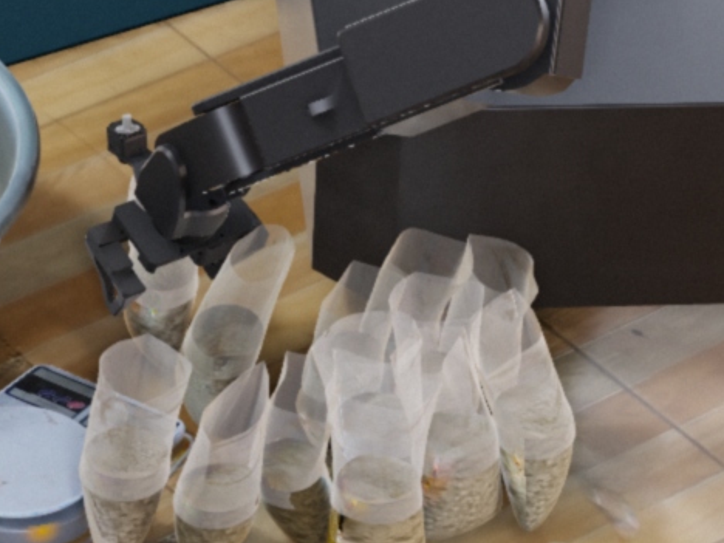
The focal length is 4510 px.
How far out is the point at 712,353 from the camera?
3.846 metres

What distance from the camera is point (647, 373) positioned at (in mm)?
3820

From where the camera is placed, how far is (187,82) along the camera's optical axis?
4.131 meters

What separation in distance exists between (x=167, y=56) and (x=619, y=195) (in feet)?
1.922

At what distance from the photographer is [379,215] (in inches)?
147.85

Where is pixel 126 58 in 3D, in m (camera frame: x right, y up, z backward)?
(-0.217, 0.196, -4.158)

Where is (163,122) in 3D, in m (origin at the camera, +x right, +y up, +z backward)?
(-0.179, 0.134, -4.080)

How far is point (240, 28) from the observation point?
165.53 inches

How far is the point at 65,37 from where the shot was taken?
4.171 metres

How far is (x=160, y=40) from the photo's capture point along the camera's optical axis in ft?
13.723

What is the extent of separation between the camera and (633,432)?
3.757m
